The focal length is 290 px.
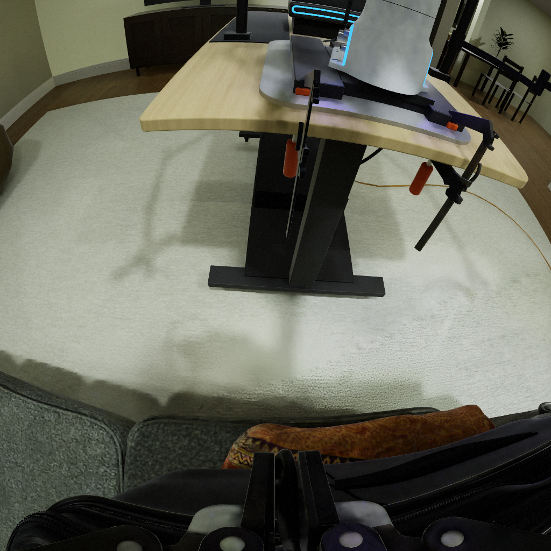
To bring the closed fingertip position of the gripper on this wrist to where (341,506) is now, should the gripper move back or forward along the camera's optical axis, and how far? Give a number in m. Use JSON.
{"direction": "back", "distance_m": 0.026}

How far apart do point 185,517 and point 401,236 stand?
134.1cm

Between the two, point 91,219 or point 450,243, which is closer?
point 91,219

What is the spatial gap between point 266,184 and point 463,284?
98.9 centimetres

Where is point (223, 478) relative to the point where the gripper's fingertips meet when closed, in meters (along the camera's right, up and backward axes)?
(-0.049, -0.111, -0.124)

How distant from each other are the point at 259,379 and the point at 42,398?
0.631 meters

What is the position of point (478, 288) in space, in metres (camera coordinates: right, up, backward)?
(0.970, -0.060, -1.123)

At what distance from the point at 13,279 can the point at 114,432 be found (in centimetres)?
116.6

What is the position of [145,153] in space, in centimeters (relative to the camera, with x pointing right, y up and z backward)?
(-75.4, 70.7, -143.3)

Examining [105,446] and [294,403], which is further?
[294,403]

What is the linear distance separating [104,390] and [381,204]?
4.729ft

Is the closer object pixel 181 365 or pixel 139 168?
pixel 181 365

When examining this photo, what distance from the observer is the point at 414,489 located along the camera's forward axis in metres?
0.104

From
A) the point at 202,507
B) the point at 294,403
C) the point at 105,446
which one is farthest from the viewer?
the point at 294,403

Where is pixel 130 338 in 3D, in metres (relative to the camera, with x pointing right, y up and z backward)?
(-0.501, -0.218, -0.882)

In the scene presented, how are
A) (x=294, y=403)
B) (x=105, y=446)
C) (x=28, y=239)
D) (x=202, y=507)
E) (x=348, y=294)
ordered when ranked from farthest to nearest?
(x=28, y=239), (x=348, y=294), (x=294, y=403), (x=105, y=446), (x=202, y=507)

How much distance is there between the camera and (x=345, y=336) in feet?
3.142

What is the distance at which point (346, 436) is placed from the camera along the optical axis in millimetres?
268

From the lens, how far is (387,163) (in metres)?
1.559

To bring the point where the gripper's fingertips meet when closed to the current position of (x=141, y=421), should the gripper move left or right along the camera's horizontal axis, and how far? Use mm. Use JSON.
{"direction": "left", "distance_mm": 209}

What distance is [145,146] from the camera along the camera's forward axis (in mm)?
1476

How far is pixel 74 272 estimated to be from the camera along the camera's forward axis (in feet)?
3.257

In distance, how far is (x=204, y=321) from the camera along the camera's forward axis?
0.945m

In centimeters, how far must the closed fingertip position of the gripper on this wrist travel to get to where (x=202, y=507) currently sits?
8.3

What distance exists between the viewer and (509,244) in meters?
1.321

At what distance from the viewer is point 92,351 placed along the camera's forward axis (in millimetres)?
838

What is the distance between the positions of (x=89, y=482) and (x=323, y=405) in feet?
2.293
